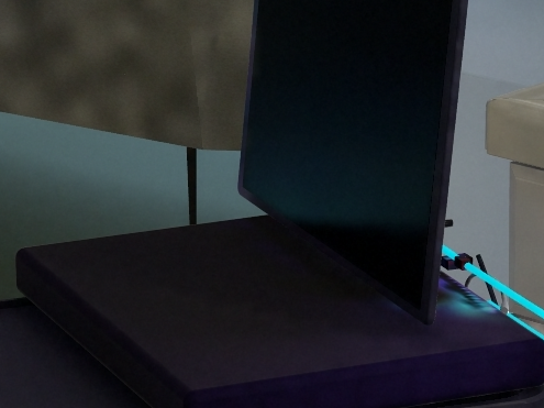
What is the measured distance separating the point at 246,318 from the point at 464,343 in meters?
0.17

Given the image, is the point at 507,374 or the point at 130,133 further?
the point at 130,133

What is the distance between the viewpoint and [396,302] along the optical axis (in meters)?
2.85

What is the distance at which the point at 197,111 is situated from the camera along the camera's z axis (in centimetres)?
519.4

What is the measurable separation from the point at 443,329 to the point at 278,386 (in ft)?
0.54

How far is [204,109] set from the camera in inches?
204.28

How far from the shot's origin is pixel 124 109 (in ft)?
17.28

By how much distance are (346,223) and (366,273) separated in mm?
51

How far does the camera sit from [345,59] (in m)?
2.92

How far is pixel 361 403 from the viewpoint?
274.1 centimetres

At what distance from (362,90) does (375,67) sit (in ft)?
0.10

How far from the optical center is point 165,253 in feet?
9.82

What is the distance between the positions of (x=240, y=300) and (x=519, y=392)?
22.8 cm

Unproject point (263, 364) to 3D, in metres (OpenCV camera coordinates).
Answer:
(-0.006, 0.116, 2.743)

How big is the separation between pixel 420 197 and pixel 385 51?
0.12m

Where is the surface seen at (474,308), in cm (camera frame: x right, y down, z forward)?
(15.2, 7.8, 285.8)

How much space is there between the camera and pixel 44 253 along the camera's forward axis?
2995mm

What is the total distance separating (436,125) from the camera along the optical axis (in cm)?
277.7

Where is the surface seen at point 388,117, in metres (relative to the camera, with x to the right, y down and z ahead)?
(0.087, -0.065, 2.853)

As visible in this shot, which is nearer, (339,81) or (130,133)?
(339,81)
